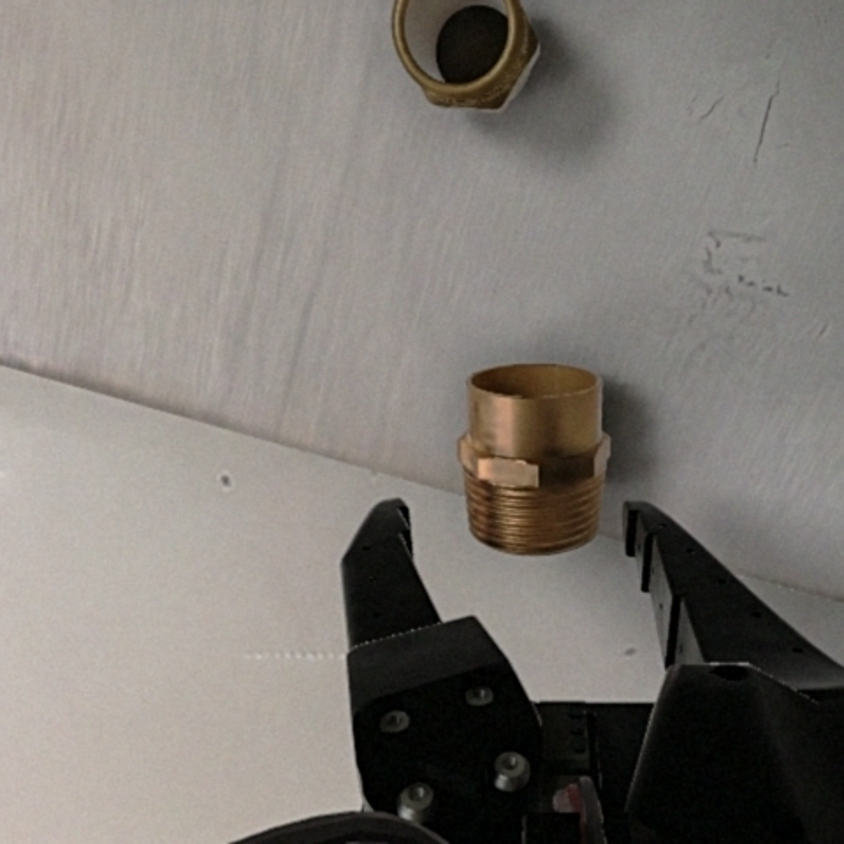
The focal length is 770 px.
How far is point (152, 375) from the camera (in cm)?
19.9
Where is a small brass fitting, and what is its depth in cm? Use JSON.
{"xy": [410, 36], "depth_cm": 14.6}
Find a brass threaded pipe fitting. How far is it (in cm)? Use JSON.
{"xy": [533, 422], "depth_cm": 16.0}
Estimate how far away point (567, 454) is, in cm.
16.4
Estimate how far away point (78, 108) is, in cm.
18.0
